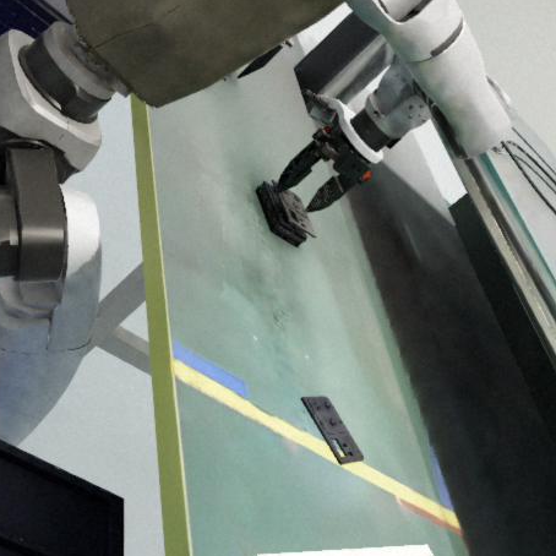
Of the black plate at [319, 418] and the point at [445, 381], the lower depth value goes to the black plate at [319, 418].
The camera is separated from the point at [544, 528] by 1.18 metres.
From where the picture was taken, the point at [59, 156] is about 0.98 metres away.
A string stretched from the point at [11, 148] to the black plate at [319, 418] would measure 0.39 metres.
As far as I can tell, the point at [283, 267] is 1.09 metres from the camera.
When the point at [445, 263] and the point at [414, 352] are compared by camera distance, the farther is the point at [445, 263].
The Euclidean distance from the point at [283, 267] to the point at [445, 263] measures 0.61 metres.
